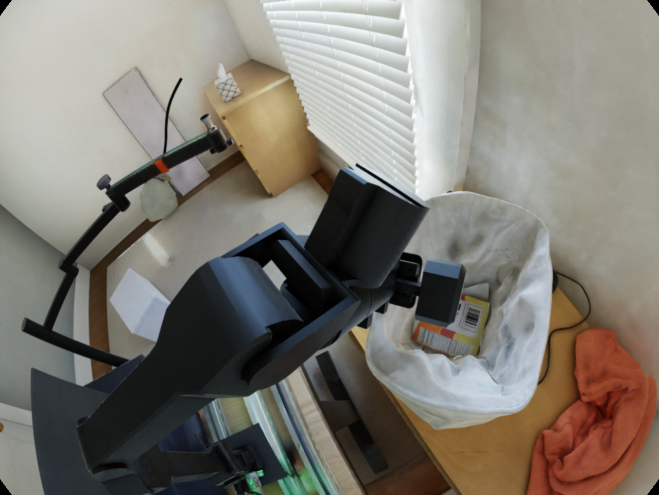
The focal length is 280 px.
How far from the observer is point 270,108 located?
145.8 cm

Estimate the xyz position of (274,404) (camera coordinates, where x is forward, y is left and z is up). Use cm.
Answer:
(57.3, 12.9, -36.9)

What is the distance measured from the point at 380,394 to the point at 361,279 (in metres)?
1.21

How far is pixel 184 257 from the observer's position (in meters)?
1.90

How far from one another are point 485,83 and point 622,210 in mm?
374

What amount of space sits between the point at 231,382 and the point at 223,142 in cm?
37.8

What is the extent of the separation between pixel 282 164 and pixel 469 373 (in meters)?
1.72

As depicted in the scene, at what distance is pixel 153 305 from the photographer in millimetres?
1497

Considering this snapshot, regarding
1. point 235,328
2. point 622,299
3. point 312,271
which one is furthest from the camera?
point 622,299

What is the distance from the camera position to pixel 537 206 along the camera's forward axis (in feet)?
1.68

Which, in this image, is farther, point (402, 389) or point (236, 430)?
point (236, 430)

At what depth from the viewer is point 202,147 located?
1.292 ft

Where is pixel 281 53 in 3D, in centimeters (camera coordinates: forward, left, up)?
(126.8, 26.5, 107.4)

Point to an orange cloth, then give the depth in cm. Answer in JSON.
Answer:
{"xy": [603, 394], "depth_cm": 29.6}

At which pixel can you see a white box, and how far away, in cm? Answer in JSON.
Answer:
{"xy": [138, 302], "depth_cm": 148.3}

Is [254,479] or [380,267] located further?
[254,479]

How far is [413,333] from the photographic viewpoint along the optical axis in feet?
1.65

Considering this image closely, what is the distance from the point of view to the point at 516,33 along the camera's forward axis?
30.1cm

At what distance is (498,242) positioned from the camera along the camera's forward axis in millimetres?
373
